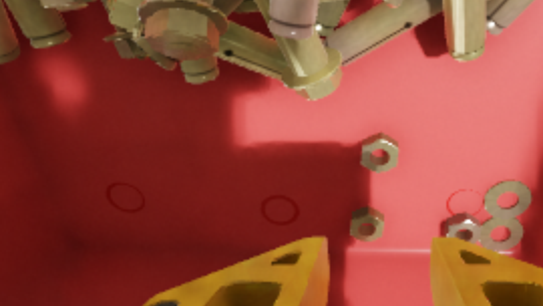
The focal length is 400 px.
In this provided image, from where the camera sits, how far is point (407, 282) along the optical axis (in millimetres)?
165

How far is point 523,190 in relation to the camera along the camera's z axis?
0.141 m

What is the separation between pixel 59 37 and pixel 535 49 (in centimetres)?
15.3

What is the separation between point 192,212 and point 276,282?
0.369 feet

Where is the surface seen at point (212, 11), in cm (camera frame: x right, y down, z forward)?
(-1.1, -3.2, 9.2)

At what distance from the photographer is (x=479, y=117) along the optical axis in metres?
0.132

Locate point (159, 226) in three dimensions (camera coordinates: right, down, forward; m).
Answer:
(-0.042, 0.030, 0.192)

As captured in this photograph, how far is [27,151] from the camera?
18.1cm

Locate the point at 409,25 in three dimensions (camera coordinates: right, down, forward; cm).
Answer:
(4.2, -3.8, 11.0)

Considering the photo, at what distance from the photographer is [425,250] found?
0.170 meters

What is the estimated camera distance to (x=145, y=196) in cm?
18.4

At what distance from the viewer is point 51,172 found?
187 millimetres

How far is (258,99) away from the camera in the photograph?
148 millimetres

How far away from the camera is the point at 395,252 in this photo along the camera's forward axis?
0.567 ft
